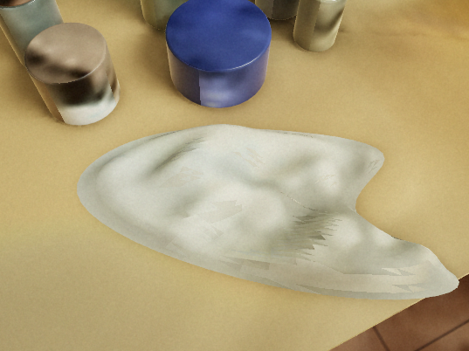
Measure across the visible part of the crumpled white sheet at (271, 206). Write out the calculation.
Real size ~ 13.4 cm
Edge pixels: (261, 282), (282, 131)
Size in pixels = sqrt((282 - 261)**2 + (282 - 131)**2) = 152 px
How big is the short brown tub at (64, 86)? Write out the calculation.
Real size ~ 9.5 cm
Edge pixels: (51, 26), (98, 120)
Size in pixels = sqrt((98 - 51)**2 + (120 - 26)**2) = 105 px
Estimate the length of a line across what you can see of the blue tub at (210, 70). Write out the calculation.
Real size ~ 9.4 cm
Edge pixels: (166, 50), (269, 50)
Size in pixels = 269 - 166 = 103 px
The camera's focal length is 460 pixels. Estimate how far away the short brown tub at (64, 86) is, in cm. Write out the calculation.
Depth = focal length * real size / size in pixels = 460 * 9.5 / 105 = 41.6 cm
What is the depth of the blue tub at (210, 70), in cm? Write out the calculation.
Depth = focal length * real size / size in pixels = 460 * 9.4 / 103 = 42.0 cm
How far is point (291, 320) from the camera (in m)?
0.352
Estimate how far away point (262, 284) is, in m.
0.366
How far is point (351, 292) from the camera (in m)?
0.359
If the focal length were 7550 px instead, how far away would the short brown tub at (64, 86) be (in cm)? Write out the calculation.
Depth = focal length * real size / size in pixels = 7550 * 9.5 / 105 = 683.1 cm
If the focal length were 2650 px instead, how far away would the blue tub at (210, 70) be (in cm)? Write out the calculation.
Depth = focal length * real size / size in pixels = 2650 * 9.4 / 103 = 241.8 cm
